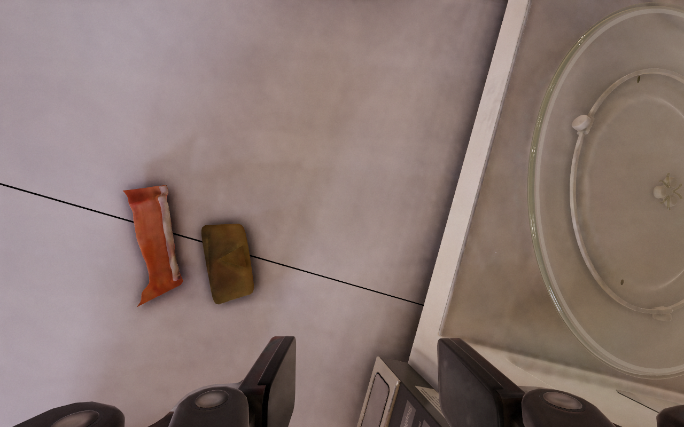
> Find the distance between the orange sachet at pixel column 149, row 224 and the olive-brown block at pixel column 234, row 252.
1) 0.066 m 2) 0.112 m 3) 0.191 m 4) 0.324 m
1) 0.066 m
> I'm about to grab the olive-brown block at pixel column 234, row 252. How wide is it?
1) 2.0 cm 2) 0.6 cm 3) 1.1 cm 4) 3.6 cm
4) 3.6 cm
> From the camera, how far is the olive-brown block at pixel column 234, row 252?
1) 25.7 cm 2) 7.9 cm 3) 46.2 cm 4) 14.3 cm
1) 25.7 cm
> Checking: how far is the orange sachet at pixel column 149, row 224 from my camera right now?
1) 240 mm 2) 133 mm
1) 240 mm
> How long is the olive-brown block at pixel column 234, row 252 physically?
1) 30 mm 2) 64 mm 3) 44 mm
2) 64 mm
